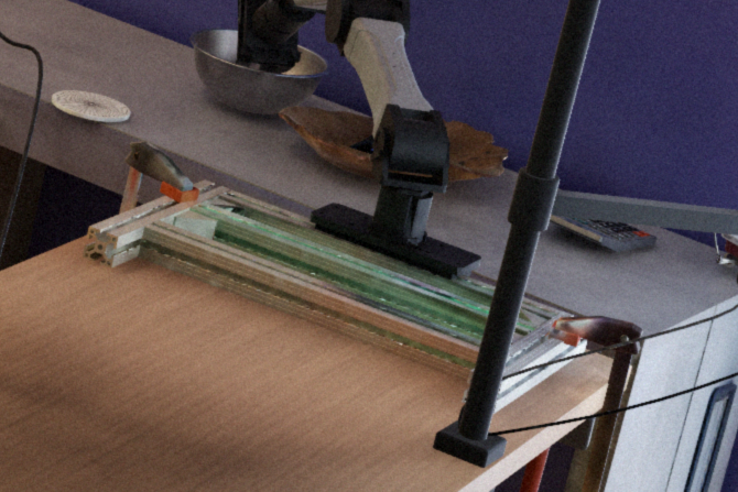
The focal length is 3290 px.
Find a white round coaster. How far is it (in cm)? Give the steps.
Position in the image: (106, 108)
Opposite edges: (51, 96), (129, 116)
Span in pixels = √((129 - 51)² + (116 - 96)²) = 81 px
Physical span ≈ 10.5 cm
Distance = focal length × physical span / span in pixels = 3290 × 10.5 / 81 = 426.5 cm
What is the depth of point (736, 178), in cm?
436.9
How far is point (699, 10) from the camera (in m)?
4.354
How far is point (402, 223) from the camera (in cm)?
380.5
